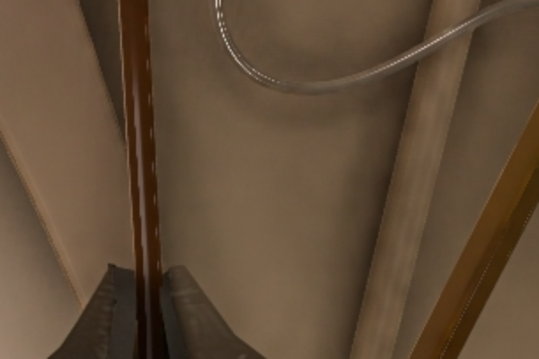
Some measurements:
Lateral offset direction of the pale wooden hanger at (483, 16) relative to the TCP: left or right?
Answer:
Compared with the jaws, the pale wooden hanger at (483, 16) is off to the right.
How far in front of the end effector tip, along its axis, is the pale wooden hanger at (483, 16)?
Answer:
Measured along the approach axis, the fingertips are short of the pale wooden hanger at (483, 16) by 5.0 centimeters.
